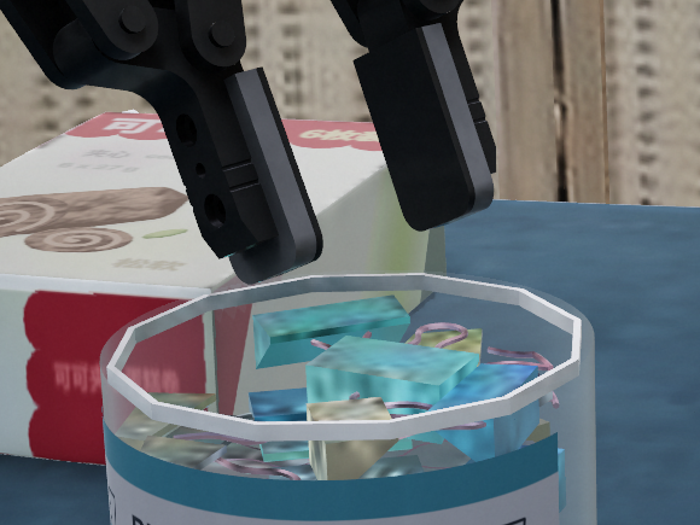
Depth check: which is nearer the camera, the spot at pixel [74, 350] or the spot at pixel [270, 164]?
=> spot at pixel [270, 164]
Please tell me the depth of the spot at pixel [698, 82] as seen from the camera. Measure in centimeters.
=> 126.0
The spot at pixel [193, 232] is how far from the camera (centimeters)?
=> 67.4
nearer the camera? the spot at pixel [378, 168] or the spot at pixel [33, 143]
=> spot at pixel [378, 168]
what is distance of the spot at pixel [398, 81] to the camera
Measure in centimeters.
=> 55.6
